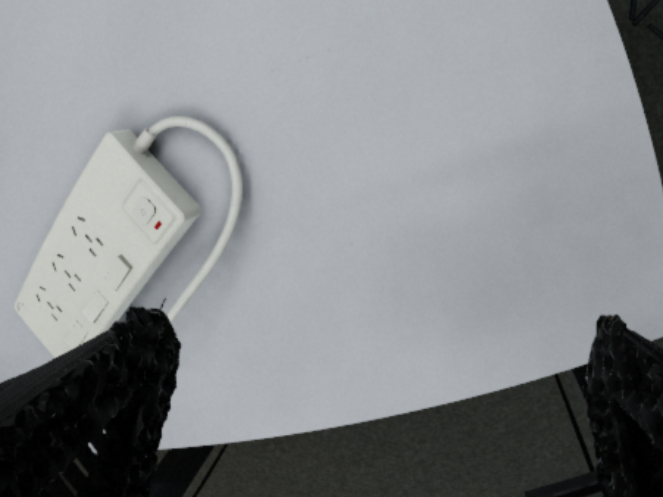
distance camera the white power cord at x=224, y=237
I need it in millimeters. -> 310 millimeters
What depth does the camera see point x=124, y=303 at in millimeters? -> 346 millimeters
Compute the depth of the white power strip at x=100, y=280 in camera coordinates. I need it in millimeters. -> 337 millimeters
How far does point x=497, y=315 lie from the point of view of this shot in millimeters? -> 306 millimeters
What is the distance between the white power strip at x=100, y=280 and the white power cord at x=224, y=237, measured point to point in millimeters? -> 115 millimeters
